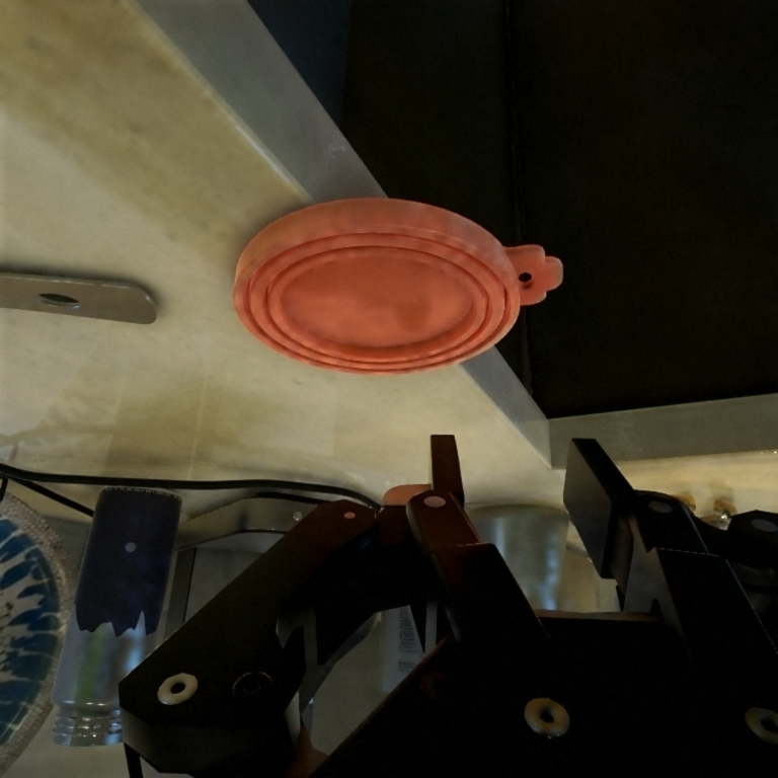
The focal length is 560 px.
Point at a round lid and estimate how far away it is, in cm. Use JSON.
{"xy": [308, 264], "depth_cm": 16.2}
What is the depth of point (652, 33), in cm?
52.1
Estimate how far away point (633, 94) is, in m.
0.506
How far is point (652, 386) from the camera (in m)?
0.408
